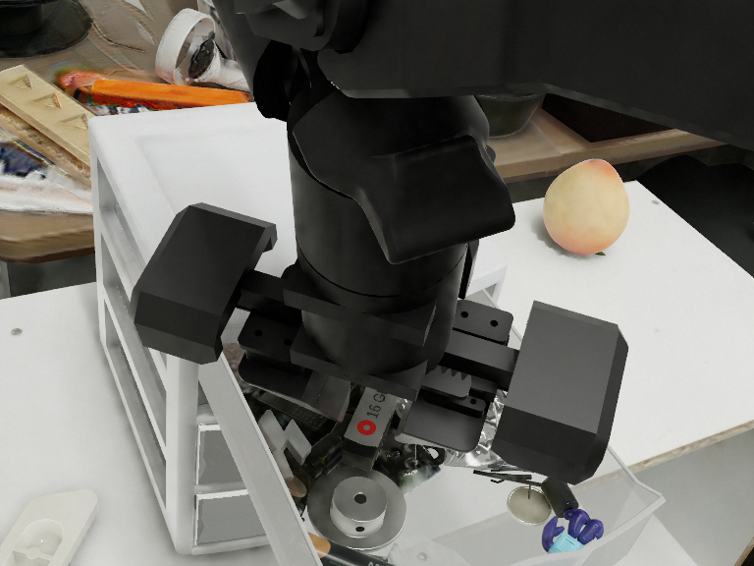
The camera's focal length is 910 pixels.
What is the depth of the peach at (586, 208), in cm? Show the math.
True size ≈ 7.9 cm
Edges: (560, 245), (615, 169)
Size in pixels = √((615 − 560)² + (245 − 169)²) = 94 px
Distance = focal length × true size / size in pixels = 910 × 7.9 / 94 = 76.5 cm
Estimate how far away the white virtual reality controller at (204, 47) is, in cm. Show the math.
True size ≈ 7.7 cm
Edges: (202, 82), (207, 14)
Size in pixels = √((207 − 202)² + (82 − 14)²) = 68 px
Distance = focal length × true size / size in pixels = 910 × 7.7 / 68 = 103.0 cm
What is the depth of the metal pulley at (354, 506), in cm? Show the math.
True size ≈ 4.6 cm
Edges: (310, 489), (404, 525)
Size in pixels = √((404 − 310)² + (525 − 489)²) = 101 px
Distance = focal length × true size / size in pixels = 910 × 4.6 / 101 = 41.4 cm
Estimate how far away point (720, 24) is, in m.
0.124
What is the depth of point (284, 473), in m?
0.399
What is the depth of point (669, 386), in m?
0.684
